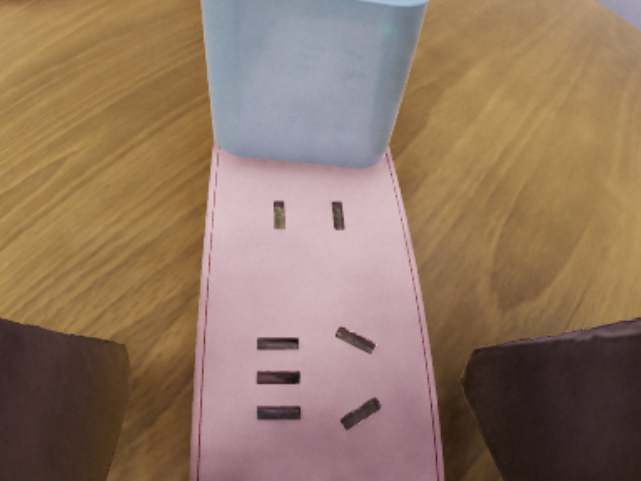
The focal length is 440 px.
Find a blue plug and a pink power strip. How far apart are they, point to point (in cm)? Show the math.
Blue plug: at (299, 32), depth: about 7.0 cm
Pink power strip: at (336, 341), depth: about 7.9 cm
Gap across the image: about 5.6 cm
Depth gap = 7.9 - 7.0 = 0.9 cm
Straight-line distance = sqrt(gap across the image^2 + depth gap^2) = sqrt(5.6^2 + 0.9^2) = 5.7 cm
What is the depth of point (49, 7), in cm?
21.0
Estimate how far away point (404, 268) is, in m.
0.086
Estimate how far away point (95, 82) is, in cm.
16.6
